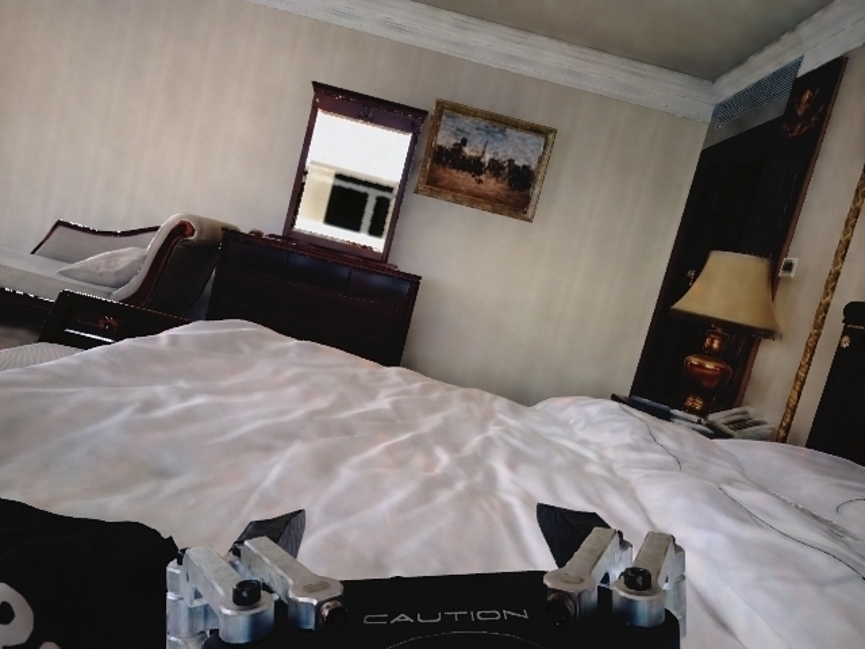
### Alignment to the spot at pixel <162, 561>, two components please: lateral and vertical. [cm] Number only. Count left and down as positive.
(+20.8, +12.3)

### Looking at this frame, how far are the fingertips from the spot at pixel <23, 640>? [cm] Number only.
32.7

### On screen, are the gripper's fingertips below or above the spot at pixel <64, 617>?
above

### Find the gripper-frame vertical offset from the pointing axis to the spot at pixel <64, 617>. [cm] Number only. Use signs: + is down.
+12.8

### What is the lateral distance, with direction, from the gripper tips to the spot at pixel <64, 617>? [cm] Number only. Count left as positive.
+24.1

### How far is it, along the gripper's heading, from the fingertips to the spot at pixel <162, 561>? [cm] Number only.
27.3

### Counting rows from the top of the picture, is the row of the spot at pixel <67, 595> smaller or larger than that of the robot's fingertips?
larger

